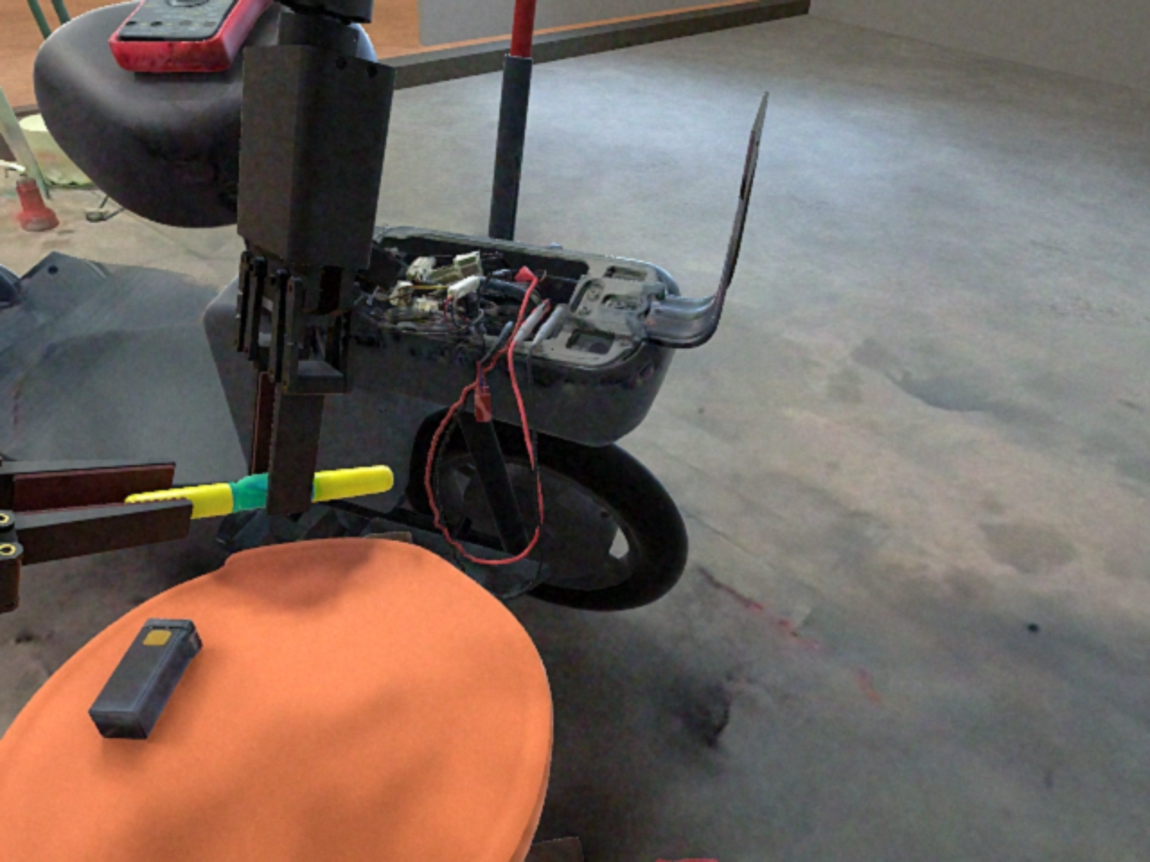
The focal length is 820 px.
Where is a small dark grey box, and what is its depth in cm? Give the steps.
Position in the image: (166, 643)
Edges: (120, 662), (172, 693)
Size in the image = √((172 - 120)² + (693 - 662)²) = 61 px
True size ≈ 3.4 cm
Distance = focal length × true size / size in the image = 820 × 3.4 / 61 = 45.7 cm
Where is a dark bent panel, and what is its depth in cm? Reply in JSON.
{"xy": [696, 324], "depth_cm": 69.3}
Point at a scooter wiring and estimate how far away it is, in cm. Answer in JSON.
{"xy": [417, 318], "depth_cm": 74.0}
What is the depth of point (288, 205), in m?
0.375
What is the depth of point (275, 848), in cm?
42.1
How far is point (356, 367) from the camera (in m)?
0.786
